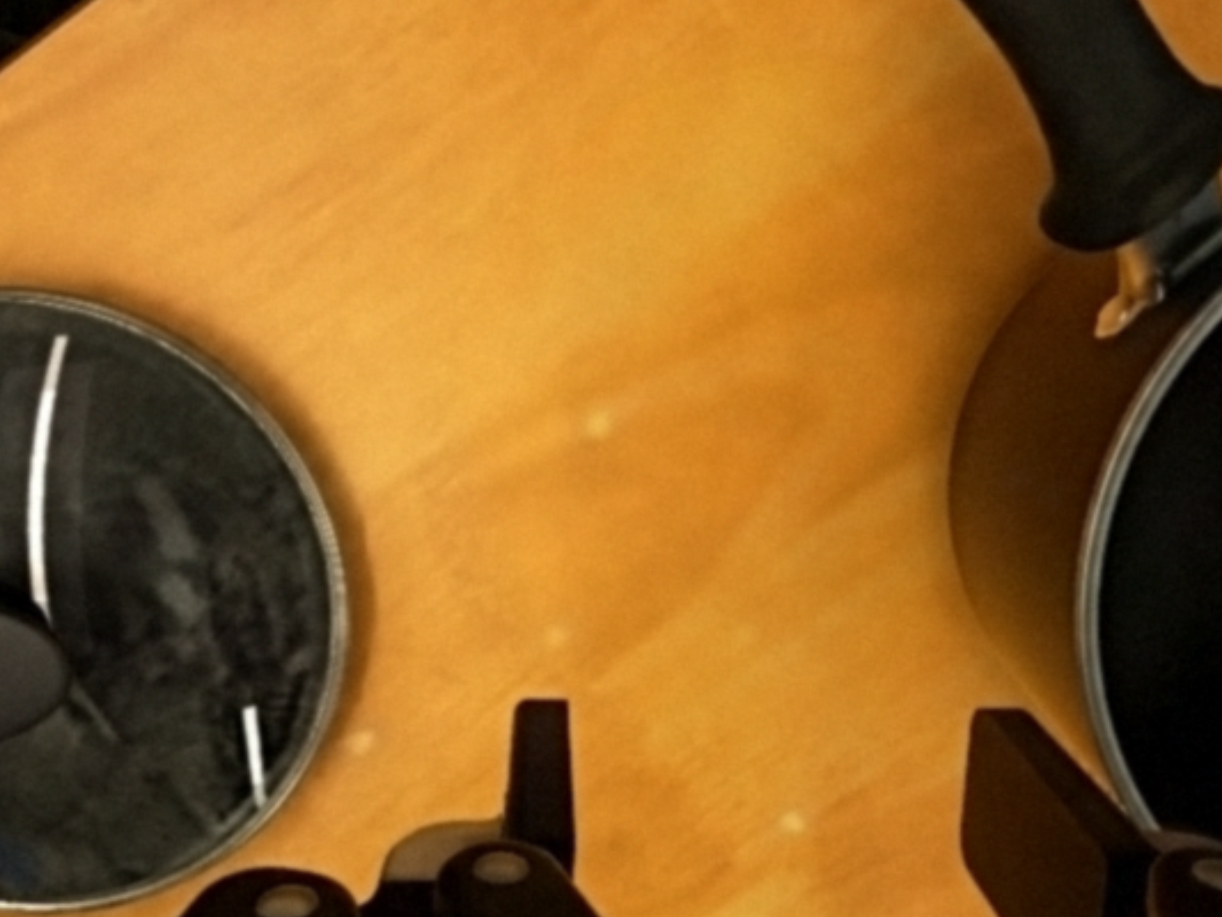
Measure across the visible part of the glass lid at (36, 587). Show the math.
Physical size ≈ 16.7 cm
Edges: (36, 287), (36, 914)
Size in the image = 914 - 287 = 627 px
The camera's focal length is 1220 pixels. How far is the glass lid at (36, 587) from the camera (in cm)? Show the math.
Distance from the camera = focal length · physical size / size in the image = 1220 · 16.7 / 627 = 32.5 cm
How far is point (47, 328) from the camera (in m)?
0.302
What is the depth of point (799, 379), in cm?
32.1
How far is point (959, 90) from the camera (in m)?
0.310
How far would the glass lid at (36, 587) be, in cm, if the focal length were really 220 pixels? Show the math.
Distance from the camera = focal length · physical size / size in the image = 220 · 16.7 / 627 = 5.9 cm
